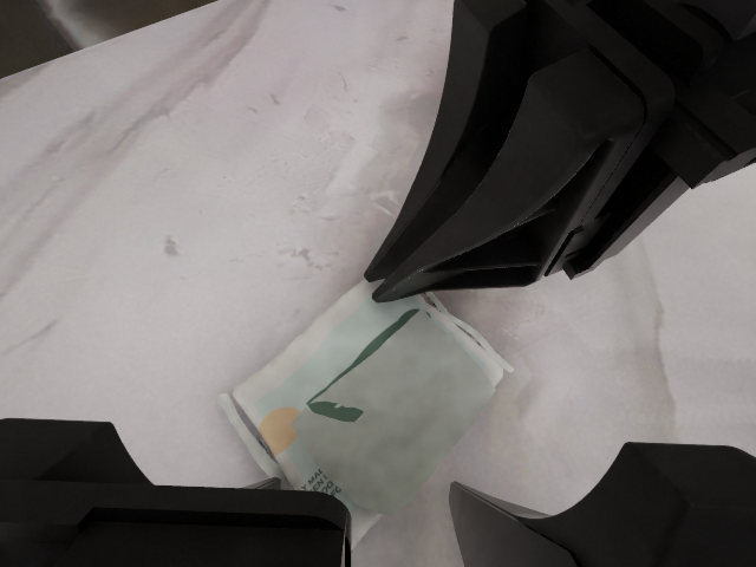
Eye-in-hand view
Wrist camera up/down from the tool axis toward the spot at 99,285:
Up
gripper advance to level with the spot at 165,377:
5 centimeters
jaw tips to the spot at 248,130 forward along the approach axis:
19 centimeters
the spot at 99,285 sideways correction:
Left 18 centimeters
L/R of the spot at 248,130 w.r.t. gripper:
Left
